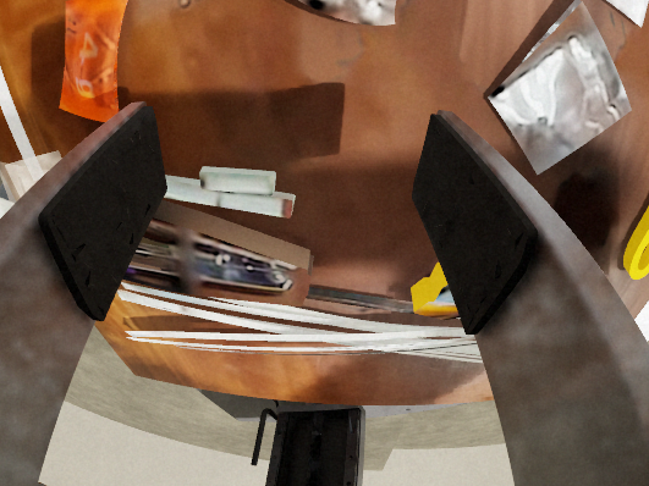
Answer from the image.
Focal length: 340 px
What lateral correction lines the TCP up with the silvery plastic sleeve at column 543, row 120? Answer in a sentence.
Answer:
Taken left-right from the claw, the silvery plastic sleeve at column 543, row 120 is located 0.088 m to the right.
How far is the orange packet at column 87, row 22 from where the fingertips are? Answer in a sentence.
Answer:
The gap between the jaw tips and the orange packet at column 87, row 22 is about 0.089 m.
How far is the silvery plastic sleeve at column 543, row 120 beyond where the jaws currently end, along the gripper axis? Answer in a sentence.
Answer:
In the gripper's forward direction, the gap from the tips to the silvery plastic sleeve at column 543, row 120 measures 0.024 m.
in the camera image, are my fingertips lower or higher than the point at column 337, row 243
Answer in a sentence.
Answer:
In the camera image, the fingertips appear higher than the point at column 337, row 243.
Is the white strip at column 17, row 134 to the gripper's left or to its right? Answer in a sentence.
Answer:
To grasp the white strip at column 17, row 134, the jaws have to slide left.
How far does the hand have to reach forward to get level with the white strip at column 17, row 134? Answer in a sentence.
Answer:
The approach-axis offset between the TCP and the white strip at column 17, row 134 is 0.049 m.
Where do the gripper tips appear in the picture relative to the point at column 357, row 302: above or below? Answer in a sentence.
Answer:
The gripper tips appear above the point at column 357, row 302 in the picture.
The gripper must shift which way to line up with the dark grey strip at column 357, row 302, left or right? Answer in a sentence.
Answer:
The dark grey strip at column 357, row 302 lies to the gripper's right.
